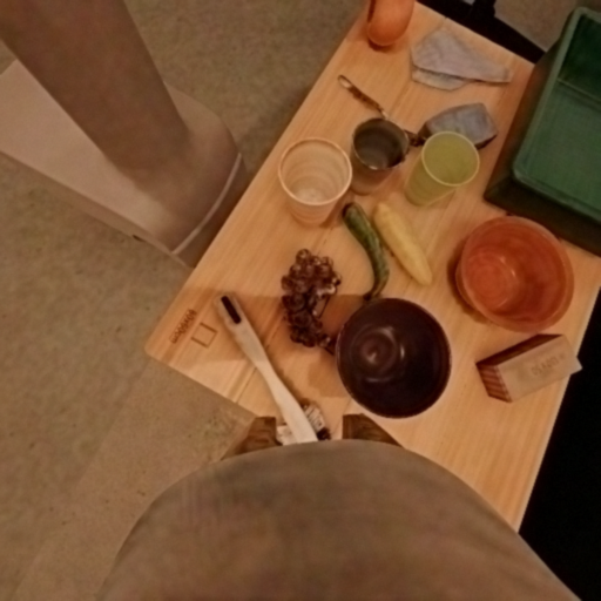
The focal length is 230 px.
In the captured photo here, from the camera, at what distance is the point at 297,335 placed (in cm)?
32.4

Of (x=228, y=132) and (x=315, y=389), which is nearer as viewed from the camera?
(x=315, y=389)

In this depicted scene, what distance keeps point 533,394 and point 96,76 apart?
0.789 meters

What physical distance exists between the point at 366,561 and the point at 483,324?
0.438 m

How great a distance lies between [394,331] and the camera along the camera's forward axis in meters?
0.345

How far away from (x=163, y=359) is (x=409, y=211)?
448 mm

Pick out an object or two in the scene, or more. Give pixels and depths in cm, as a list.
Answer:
- dark purple grapes (304, 299): 33.5 cm
- dark purple bowl (404, 363): 33.9 cm
- orange bowl (508, 288): 37.1 cm
- grey blue cloth (448, 60): 41.6 cm
- green cup (446, 152): 34.1 cm
- dark grey container (370, 136): 33.5 cm

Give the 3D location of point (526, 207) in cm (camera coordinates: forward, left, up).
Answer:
(36.0, -35.4, 14.6)

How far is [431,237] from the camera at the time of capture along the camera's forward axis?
1.245 feet

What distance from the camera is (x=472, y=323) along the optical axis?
1.193 feet

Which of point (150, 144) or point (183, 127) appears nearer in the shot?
point (150, 144)

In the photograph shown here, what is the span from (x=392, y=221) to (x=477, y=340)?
0.231 metres

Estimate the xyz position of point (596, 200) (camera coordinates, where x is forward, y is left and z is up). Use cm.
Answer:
(40.1, -51.9, 17.6)

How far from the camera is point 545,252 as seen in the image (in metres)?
0.336

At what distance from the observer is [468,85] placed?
423 mm

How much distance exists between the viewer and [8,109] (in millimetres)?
514

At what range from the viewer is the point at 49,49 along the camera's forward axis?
281mm

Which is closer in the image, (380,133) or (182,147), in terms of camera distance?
(380,133)
